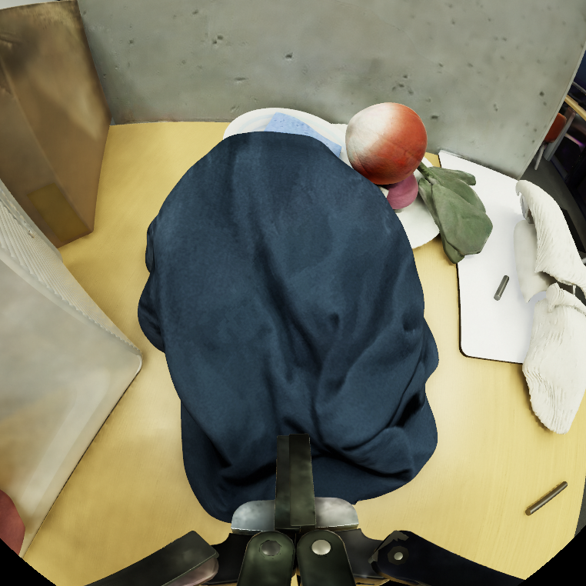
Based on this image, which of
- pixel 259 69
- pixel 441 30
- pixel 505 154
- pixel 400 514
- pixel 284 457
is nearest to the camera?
pixel 284 457

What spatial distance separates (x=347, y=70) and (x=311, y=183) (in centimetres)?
21.2

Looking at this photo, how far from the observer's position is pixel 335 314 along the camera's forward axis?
0.153 metres

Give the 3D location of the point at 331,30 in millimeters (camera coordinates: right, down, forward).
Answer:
(47, -298, 213)

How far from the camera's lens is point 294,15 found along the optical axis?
201 mm

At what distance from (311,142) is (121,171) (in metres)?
0.265

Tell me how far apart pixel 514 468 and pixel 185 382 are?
0.273 m

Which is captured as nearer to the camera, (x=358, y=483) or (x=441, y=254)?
(x=358, y=483)

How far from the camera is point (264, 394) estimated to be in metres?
0.161

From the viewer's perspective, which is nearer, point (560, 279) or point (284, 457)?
point (284, 457)

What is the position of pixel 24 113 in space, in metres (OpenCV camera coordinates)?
(-0.222, -0.135, 0.112)

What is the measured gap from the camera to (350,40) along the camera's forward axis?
220 millimetres

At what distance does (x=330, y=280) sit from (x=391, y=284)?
0.146 feet

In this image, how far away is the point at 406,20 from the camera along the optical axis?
180 mm

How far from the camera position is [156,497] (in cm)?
15.0

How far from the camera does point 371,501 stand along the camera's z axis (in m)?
0.156

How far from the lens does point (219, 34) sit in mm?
229
